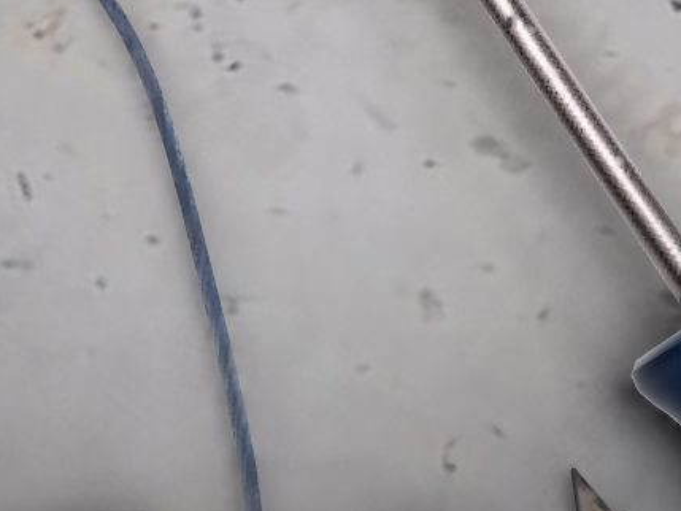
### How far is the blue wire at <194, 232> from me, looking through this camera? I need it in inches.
The blue wire at <194, 232> sits about 5.9 in away.

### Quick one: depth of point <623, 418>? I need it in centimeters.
Estimated at 14.8 cm.

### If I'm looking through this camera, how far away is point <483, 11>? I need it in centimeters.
Depth: 16.3 cm.

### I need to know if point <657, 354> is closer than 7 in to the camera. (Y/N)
Y.

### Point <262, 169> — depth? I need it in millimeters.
156 mm from the camera.

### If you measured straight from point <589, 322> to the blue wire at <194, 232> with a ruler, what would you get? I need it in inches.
roughly 2.0 in

